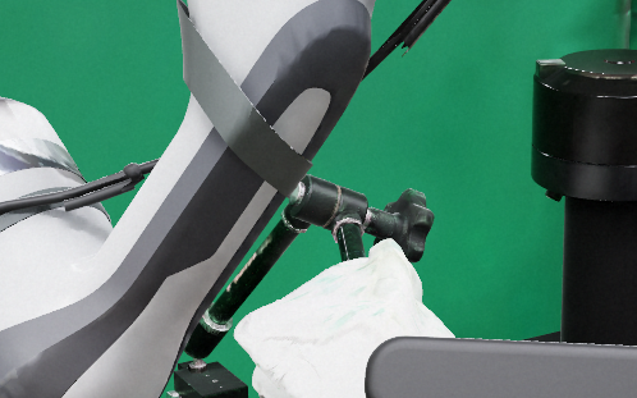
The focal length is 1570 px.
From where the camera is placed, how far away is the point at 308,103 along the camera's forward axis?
0.65m

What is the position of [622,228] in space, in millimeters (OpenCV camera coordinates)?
(268, 26, 1383)

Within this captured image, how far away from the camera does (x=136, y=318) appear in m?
0.67

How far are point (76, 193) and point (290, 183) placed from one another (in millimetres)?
99

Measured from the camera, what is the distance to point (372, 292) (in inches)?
44.53

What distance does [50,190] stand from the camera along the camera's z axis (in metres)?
0.72

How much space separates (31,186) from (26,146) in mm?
25

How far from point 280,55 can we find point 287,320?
0.52 metres

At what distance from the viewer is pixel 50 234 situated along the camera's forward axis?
70.0 centimetres

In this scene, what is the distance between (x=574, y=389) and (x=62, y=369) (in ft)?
0.83

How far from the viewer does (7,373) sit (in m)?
0.67

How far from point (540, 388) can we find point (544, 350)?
0.01 m

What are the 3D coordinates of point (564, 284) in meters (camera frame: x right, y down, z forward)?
(0.228, 0.079, 1.451)

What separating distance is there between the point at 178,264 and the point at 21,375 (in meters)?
0.08

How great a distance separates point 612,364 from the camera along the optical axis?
50.6 cm

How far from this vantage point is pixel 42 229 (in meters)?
0.70

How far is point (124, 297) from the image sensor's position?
26.19 inches

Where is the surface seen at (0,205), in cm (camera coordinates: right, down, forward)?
(-14.1, 0.3, 69.8)
